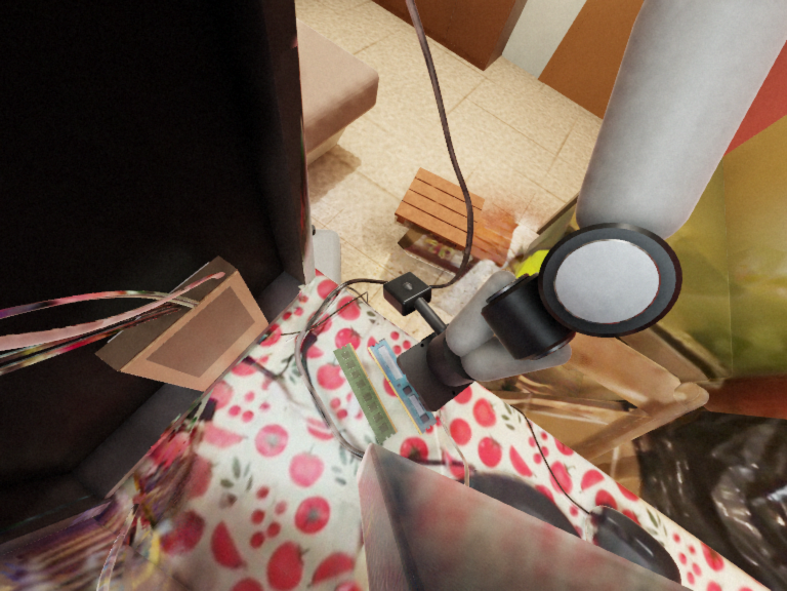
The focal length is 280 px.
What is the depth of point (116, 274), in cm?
18.6
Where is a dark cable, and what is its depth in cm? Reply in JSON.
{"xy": [469, 218], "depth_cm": 40.7}
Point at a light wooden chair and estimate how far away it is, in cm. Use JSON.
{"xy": [638, 388], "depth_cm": 51.1}
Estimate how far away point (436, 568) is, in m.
0.071
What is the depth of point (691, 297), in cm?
67.4
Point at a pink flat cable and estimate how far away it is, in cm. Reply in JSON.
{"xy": [7, 341], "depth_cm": 8.4}
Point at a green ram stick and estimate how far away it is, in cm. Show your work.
Pixel: (368, 392)
Endpoints: (341, 346), (388, 438)
Span in the image = sqrt((388 - 341)^2 + (438 - 346)^2) = 103 px
Physical span: about 13.1 cm
Distance from the camera = focal length * physical span / span in the image = 280 * 13.1 / 103 = 35.6 cm
